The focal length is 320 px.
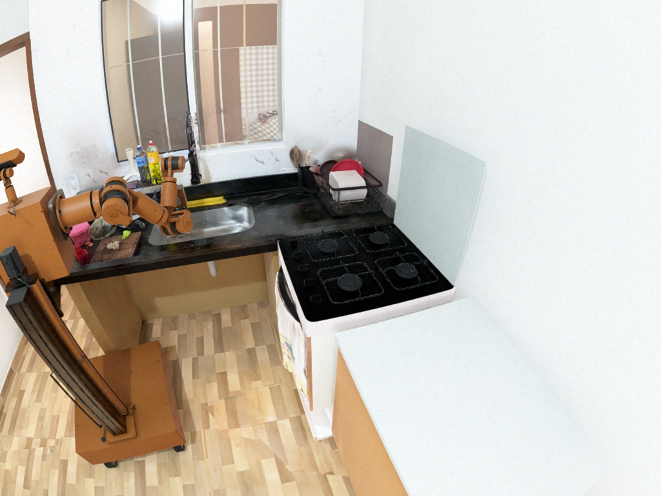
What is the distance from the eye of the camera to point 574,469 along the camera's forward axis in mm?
511

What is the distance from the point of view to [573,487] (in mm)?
469

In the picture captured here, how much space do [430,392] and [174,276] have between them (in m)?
1.851

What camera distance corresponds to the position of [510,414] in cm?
69.8

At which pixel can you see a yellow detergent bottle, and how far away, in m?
(153, 150), 1.439 m

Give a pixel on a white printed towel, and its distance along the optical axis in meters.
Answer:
(290, 361), 1.371 meters

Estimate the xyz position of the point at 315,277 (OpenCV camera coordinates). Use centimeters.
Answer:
(-5.4, 11.0, 117.5)

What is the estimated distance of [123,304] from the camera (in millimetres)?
1794

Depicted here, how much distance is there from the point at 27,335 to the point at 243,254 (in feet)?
3.210

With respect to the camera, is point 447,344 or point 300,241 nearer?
point 447,344

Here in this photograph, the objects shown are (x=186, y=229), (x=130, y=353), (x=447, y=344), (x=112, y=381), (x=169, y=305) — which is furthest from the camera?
(x=169, y=305)

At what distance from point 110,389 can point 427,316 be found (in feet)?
4.465

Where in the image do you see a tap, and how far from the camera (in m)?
(195,170), 1.461 m

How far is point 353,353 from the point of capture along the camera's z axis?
0.905 meters

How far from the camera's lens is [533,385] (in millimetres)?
769

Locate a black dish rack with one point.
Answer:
(326, 198)

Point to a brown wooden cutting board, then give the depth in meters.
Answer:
[126, 252], 1.276 meters

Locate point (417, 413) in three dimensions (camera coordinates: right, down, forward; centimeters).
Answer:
(22.9, 43.6, 73.0)

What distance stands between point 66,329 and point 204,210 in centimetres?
104.2

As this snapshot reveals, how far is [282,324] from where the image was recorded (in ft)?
4.117

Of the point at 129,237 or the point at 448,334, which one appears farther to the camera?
the point at 129,237

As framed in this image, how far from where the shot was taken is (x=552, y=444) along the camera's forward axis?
0.594 metres
